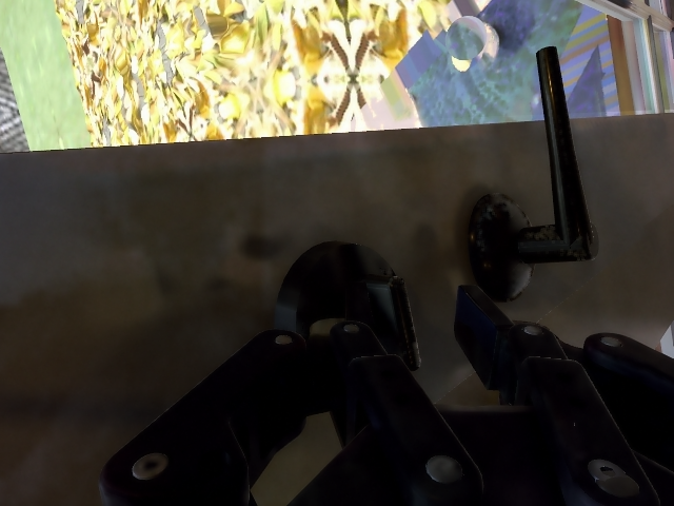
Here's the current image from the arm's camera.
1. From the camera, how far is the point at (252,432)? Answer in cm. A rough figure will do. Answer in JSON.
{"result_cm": 10}
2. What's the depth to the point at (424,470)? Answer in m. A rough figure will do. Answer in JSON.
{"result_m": 0.07}
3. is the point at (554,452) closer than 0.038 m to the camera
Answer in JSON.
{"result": false}
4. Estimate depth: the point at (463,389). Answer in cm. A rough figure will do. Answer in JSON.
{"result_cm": 25}
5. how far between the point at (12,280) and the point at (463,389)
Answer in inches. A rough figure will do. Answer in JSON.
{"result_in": 8}
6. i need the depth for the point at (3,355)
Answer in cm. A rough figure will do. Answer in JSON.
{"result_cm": 11}
